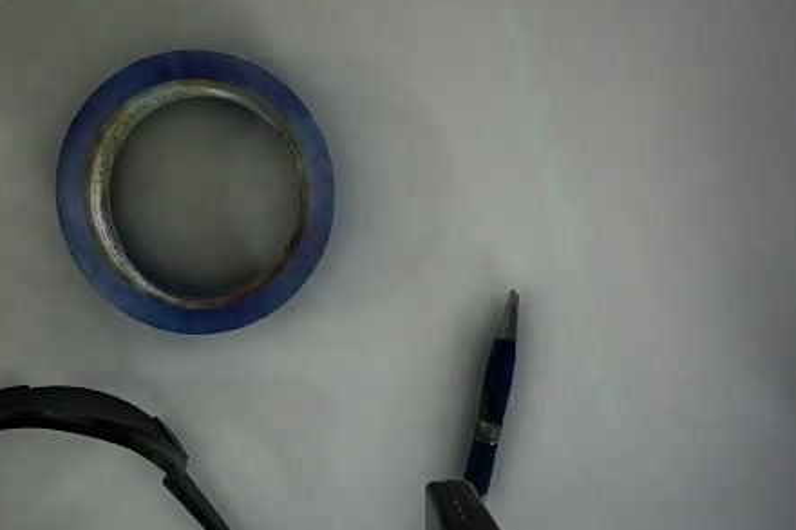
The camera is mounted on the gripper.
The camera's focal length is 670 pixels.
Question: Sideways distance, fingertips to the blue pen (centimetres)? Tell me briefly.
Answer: 3.8 centimeters to the right or so.

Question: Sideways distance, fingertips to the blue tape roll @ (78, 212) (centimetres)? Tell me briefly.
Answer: 11.2 centimeters to the left or so.

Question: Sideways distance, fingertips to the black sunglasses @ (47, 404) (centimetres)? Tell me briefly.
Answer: 12.4 centimeters to the left or so.

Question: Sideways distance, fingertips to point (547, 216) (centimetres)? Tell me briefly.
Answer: 5.7 centimeters to the right or so.

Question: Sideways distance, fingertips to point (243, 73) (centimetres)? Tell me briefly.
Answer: 5.6 centimeters to the left or so.

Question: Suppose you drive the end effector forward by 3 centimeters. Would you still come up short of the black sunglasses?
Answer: yes

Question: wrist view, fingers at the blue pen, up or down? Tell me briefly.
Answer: Up, in the image.

